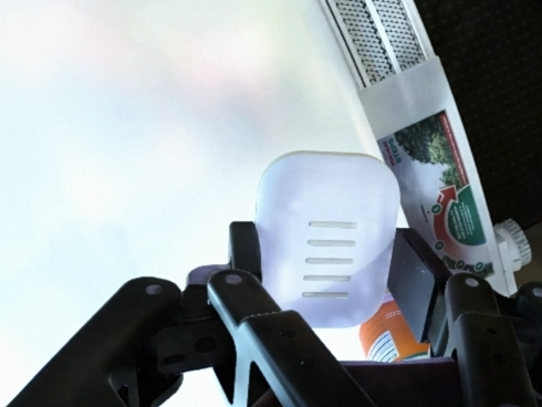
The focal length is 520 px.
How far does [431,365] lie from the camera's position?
96 millimetres

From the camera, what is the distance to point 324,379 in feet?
0.263

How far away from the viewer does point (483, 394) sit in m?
0.078

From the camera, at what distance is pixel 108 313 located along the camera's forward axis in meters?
0.101

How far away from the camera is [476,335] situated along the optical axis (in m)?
0.095

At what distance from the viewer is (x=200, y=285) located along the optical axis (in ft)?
0.419

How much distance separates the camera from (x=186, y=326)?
113 mm

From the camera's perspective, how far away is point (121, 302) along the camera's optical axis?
10.6 centimetres

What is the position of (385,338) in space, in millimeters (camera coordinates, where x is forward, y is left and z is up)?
(304, -70, -82)

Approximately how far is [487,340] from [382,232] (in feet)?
0.214

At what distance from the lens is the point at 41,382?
78 mm

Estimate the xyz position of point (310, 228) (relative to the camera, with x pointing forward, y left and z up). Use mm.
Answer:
(153, -12, -7)

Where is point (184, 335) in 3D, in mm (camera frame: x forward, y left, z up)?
(113, 19, -30)
